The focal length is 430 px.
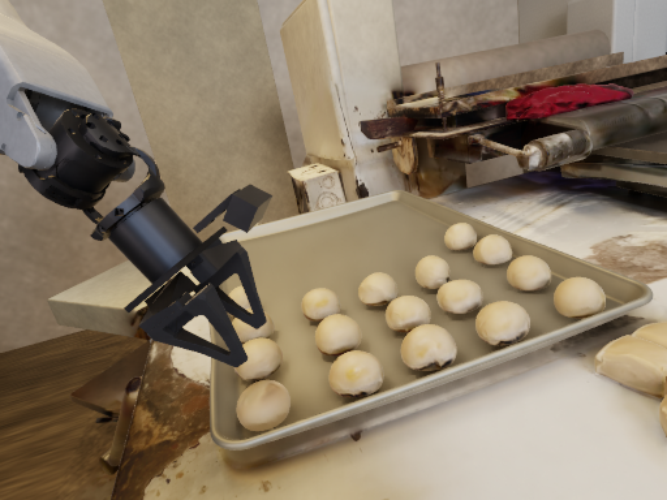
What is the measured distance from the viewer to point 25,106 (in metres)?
0.33

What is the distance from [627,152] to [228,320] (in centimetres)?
69.3

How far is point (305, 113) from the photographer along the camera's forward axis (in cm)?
133.9

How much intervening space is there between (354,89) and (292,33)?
1.210 feet

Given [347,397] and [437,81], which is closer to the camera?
[347,397]

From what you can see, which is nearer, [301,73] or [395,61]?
[395,61]

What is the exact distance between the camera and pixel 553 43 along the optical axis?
113.3cm

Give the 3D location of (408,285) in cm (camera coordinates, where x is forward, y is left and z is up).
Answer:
(63.6, -11.0, -5.3)

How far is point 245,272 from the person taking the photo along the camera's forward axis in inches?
16.76

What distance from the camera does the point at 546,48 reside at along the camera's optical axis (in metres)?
1.12

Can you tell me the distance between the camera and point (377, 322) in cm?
55.6

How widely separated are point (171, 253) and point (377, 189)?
0.79 m

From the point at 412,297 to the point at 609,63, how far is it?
1031mm

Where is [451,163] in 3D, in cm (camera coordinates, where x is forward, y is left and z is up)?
(113.1, -30.8, 22.6)

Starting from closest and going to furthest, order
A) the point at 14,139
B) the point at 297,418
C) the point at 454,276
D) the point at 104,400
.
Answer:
the point at 14,139
the point at 297,418
the point at 454,276
the point at 104,400

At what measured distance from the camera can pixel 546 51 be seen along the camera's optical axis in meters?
1.12

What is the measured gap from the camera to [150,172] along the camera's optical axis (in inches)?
14.59
